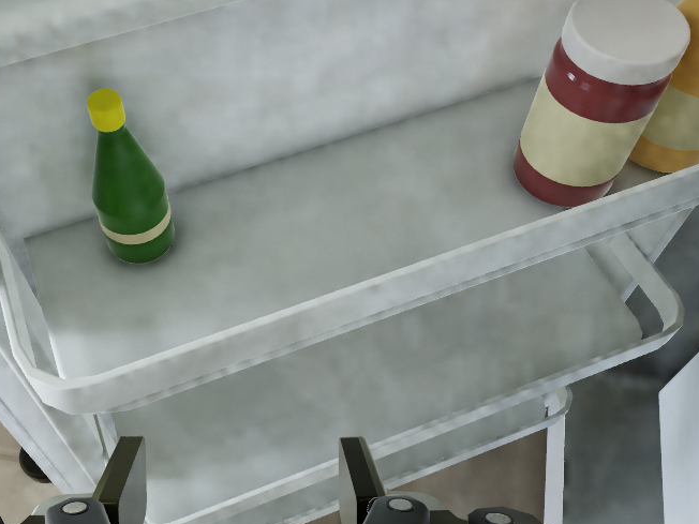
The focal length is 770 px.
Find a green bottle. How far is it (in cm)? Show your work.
Location: (137, 230)
Endpoints: (92, 183), (156, 168)
Apparent size = √((156 − 92)² + (183 − 168)²) = 66 px
Physical size ≈ 3.8 cm
Depth = focal length × physical size ÷ apparent size = 770 × 3.8 ÷ 66 = 44.3 cm
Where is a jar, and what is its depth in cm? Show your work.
Location: (569, 160)
Endpoints: (544, 70), (647, 122)
Apparent size = √((647 − 544)² + (122 − 70)²) = 115 px
Physical size ≈ 6.5 cm
Depth = focal length × physical size ÷ apparent size = 770 × 6.5 ÷ 115 = 43.5 cm
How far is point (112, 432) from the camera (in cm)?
80.5
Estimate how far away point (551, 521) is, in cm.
109.8
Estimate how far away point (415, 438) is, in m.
0.68
